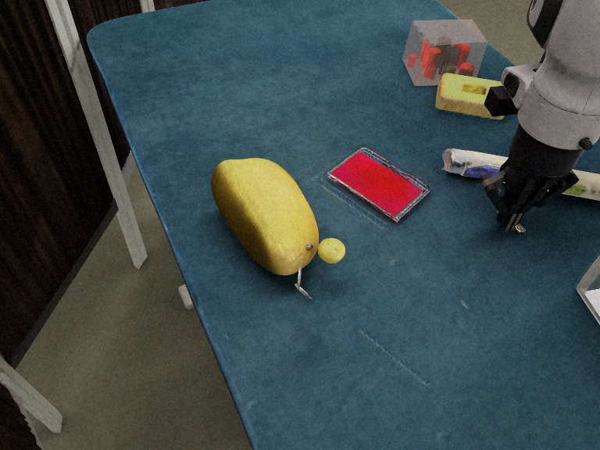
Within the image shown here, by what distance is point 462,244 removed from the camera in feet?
2.319

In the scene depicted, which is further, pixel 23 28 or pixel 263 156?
pixel 23 28

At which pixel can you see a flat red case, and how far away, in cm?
(367, 181), 75.6 cm

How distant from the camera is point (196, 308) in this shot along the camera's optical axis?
0.634 metres

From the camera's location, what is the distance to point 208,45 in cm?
97.7

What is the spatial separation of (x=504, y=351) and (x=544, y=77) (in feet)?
1.000

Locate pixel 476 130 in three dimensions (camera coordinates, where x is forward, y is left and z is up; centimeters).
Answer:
(85.6, -28.6, 15.3)

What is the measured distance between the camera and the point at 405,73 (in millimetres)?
947

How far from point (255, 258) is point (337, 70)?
46.5cm

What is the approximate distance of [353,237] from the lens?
2.315 feet

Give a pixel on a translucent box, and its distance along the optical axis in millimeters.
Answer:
(466, 48), 883 millimeters

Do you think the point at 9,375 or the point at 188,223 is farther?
the point at 9,375

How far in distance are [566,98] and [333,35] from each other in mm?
586

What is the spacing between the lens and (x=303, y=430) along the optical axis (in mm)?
544

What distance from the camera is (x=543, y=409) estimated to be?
0.568m

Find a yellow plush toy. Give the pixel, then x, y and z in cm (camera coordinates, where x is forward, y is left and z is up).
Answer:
(255, 194), at (62.3, 5.3, 3.6)

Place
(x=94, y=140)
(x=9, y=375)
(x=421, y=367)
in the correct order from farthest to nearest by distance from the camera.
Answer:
1. (x=94, y=140)
2. (x=9, y=375)
3. (x=421, y=367)

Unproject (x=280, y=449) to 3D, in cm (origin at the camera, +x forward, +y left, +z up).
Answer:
(53.1, 2.0, -22.6)

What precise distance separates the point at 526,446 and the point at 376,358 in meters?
0.174

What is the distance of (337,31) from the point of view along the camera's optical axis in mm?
1026
